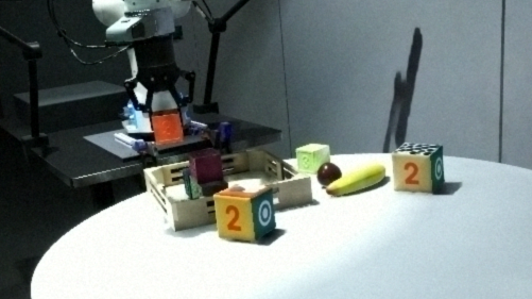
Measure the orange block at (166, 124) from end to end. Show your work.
Real size ≈ 6.5 cm
Edge pixels: (165, 109), (169, 142)
Apparent size = √((169 - 165)² + (142 - 109)²) = 33 px
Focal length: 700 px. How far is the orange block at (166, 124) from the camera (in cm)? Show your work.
Depth = focal length × real size / apparent size = 700 × 6.5 / 33 = 137.9 cm
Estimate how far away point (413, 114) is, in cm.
226.4
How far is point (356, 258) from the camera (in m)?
1.094
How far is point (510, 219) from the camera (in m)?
1.178
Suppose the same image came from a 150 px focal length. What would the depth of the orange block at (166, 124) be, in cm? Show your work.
Depth = focal length × real size / apparent size = 150 × 6.5 / 33 = 29.5 cm
